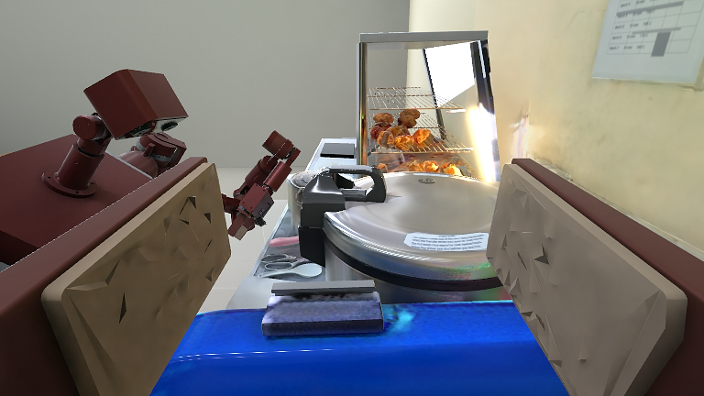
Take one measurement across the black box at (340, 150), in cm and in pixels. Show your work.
Physical size ≈ 20.8 cm
Opposite edges: (321, 150), (354, 150)
Size in pixels = 354 - 321 = 33 px
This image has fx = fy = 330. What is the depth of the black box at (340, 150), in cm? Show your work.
Distance from the camera = focal length × physical size / size in pixels = 330 × 20.8 / 33 = 208.0 cm
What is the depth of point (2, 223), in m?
0.40
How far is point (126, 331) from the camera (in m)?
0.04
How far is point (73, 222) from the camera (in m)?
0.47
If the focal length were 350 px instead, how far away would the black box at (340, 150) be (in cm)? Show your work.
Distance from the camera = focal length × physical size / size in pixels = 350 × 20.8 / 33 = 220.6 cm
